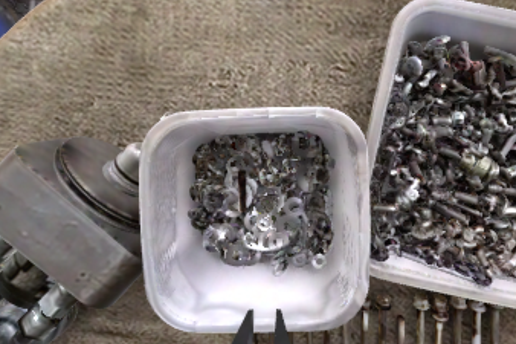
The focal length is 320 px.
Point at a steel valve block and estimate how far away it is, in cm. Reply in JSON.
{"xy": [60, 230], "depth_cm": 13.9}
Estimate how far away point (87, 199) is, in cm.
14.2
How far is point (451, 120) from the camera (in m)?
0.173
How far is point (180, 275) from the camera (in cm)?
16.1
